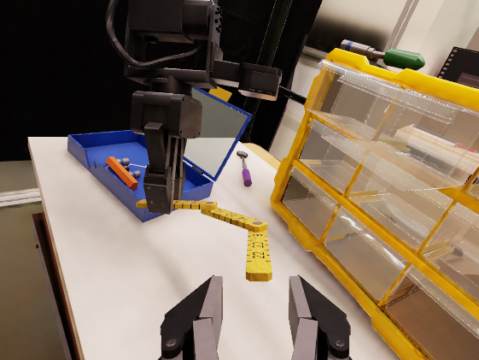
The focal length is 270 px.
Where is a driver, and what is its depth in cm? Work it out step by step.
Position in the image: (401, 61)
Opposite edges: (366, 52), (425, 63)
Size in pixels = sqrt((425 - 366)^2 + (63 - 52)^2) = 60 px
Real size: about 8.5 cm
Depth = focal length * real size / size in pixels = 270 * 8.5 / 60 = 38.2 cm
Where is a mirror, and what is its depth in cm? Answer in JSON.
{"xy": [245, 174], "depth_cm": 61.8}
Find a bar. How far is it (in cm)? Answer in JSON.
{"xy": [123, 173], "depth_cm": 47.3}
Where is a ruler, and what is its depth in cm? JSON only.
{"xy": [258, 246], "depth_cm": 22.6}
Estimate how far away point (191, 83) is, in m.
0.305
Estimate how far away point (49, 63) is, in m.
1.260
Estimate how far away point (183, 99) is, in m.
0.285
